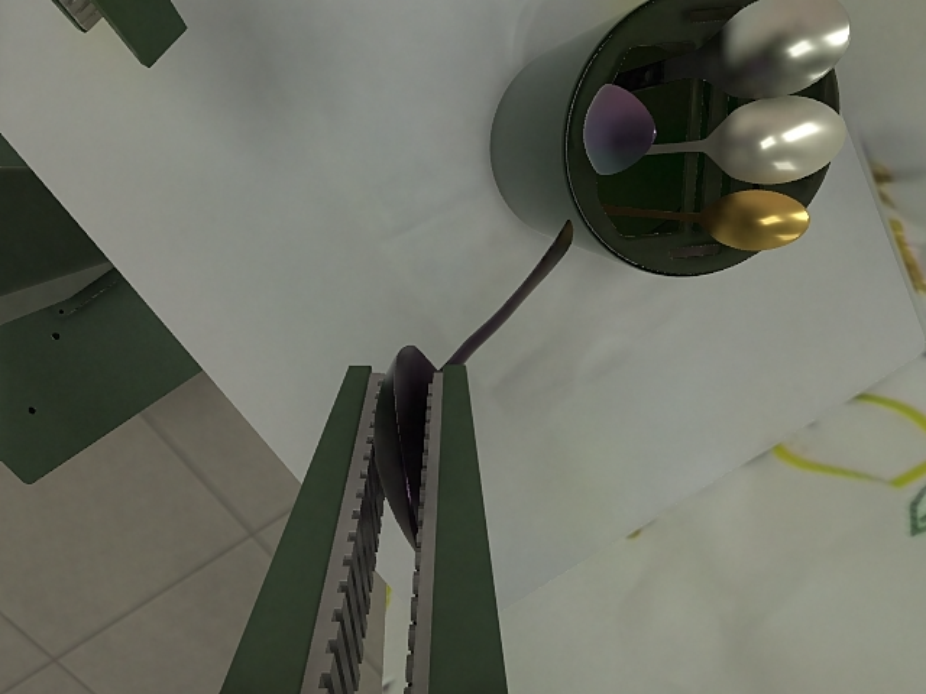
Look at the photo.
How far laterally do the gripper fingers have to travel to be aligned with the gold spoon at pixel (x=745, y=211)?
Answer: The left/right gap between the gripper fingers and the gold spoon at pixel (x=745, y=211) measures 143 millimeters right.
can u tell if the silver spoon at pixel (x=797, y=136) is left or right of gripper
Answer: With the gripper as reference, the silver spoon at pixel (x=797, y=136) sits to the right.
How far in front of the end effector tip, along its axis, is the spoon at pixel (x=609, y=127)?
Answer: The forward distance from the fingertips along the tool axis to the spoon at pixel (x=609, y=127) is 167 millimeters.
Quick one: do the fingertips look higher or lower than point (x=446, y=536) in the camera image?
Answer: In the camera image, the fingertips appear higher than point (x=446, y=536).
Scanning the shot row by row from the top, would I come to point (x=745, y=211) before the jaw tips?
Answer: Yes.
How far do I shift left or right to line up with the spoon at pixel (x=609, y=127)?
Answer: I need to move sideways to line up with the spoon at pixel (x=609, y=127), and the move is 75 millimeters right.
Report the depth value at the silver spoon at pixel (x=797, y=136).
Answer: Looking through the camera, the silver spoon at pixel (x=797, y=136) is about 260 millimeters away.
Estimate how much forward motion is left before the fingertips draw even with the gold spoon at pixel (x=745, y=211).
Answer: Along where the gripper points, the separation between its tips and the gold spoon at pixel (x=745, y=211) is 166 millimeters.
